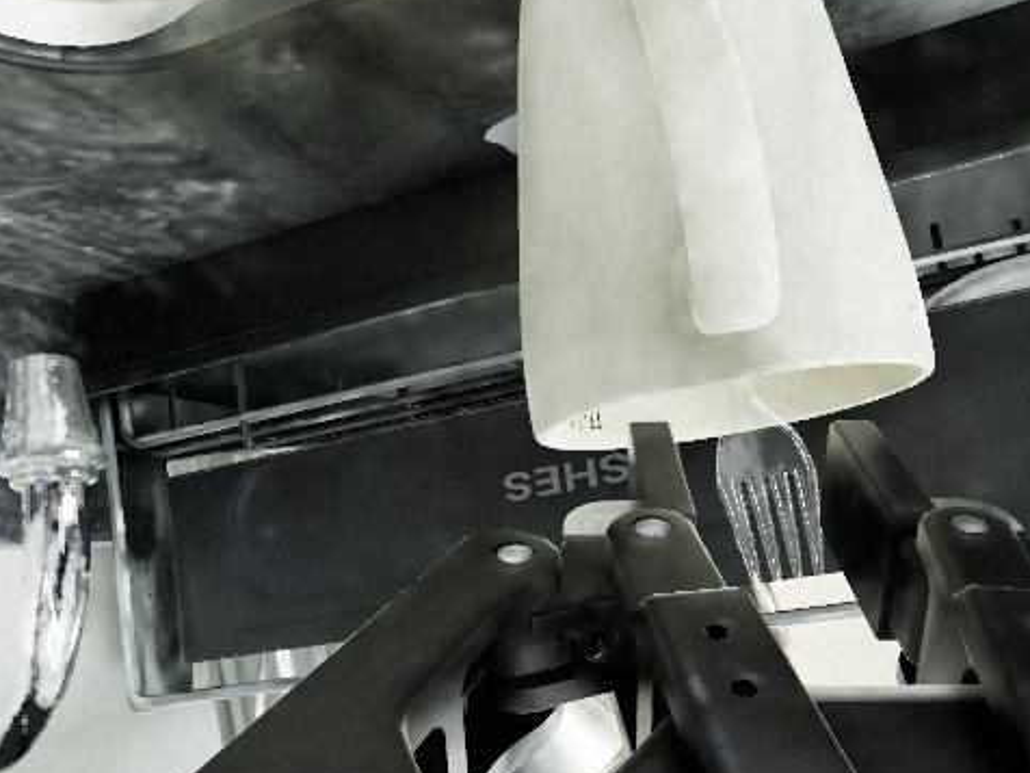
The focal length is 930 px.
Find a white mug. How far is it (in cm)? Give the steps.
Position in the image: (682, 252)
Endpoints: (519, 200), (878, 161)
Size in the image = √((878 - 519)² + (200 - 161)²) = 361 px
Real size ≈ 7.6 cm
Distance from the camera = focal length × real size / size in the image = 930 × 7.6 / 361 = 19.6 cm
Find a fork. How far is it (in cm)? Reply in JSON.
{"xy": [758, 431], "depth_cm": 25.9}
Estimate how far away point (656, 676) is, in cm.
9.7
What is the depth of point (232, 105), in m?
0.256
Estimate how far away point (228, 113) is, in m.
0.260
